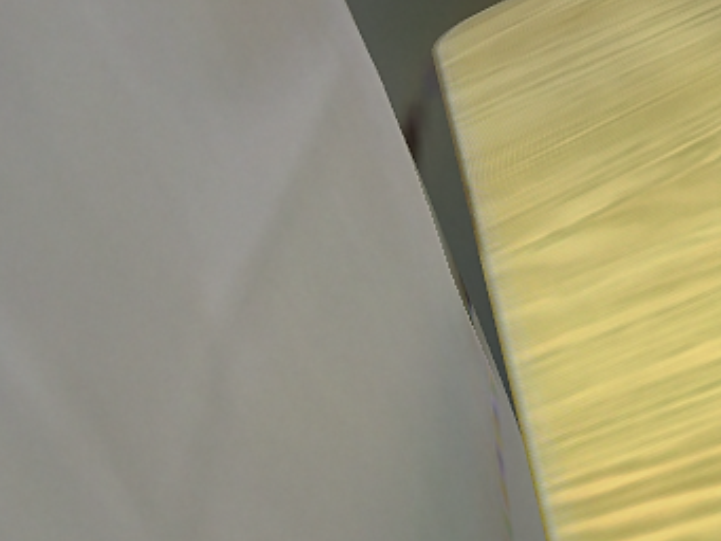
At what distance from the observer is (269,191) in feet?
0.907

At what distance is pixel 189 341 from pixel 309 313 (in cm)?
4.6

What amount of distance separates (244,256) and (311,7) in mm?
111

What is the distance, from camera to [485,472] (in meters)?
0.368

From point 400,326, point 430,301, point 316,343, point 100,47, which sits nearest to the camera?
point 100,47

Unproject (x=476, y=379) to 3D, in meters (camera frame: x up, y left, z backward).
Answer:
(-0.035, -0.038, -0.393)

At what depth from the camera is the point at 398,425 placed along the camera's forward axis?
306 mm

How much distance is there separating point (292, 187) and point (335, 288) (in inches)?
1.06

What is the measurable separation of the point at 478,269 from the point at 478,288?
0.012m

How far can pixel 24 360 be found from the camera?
0.197 metres

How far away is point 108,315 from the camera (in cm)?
21.8

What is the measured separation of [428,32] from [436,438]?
34.8 centimetres

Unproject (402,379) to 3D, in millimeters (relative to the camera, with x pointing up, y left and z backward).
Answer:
(-29, -11, -318)

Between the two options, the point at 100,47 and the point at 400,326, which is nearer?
the point at 100,47

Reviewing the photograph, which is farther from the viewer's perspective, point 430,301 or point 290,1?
point 430,301

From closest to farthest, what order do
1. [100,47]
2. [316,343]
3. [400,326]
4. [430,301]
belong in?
1. [100,47]
2. [316,343]
3. [400,326]
4. [430,301]

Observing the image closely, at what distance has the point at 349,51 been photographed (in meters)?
0.358

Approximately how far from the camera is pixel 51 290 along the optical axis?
208mm

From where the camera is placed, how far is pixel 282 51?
1.026 ft

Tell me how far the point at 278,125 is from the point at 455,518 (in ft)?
0.390

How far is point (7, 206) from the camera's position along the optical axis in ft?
0.668

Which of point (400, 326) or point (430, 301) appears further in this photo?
point (430, 301)

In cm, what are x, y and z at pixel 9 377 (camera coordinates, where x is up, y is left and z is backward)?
(-1.7, 5.7, -19.2)
